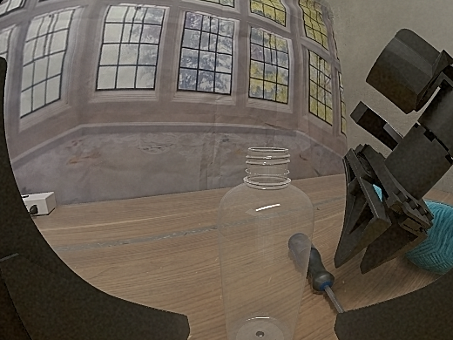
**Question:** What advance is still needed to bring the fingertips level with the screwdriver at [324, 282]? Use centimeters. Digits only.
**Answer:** 12.4

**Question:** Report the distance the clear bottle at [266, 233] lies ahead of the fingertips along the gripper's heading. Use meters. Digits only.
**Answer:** 0.021

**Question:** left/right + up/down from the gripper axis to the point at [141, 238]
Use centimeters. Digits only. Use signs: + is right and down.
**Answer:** [-20.9, +5.2]

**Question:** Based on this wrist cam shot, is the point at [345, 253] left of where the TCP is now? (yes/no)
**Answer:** No

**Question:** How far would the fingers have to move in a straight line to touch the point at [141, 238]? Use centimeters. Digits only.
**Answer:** 32.9

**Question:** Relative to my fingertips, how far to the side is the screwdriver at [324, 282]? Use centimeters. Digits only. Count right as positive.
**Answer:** +7.5

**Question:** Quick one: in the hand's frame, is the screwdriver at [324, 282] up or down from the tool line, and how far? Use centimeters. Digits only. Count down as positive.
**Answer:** +5.4

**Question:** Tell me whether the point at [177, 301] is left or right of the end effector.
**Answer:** left

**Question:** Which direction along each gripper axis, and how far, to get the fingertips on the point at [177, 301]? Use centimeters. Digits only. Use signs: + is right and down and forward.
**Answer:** [-9.2, +7.5, +11.4]

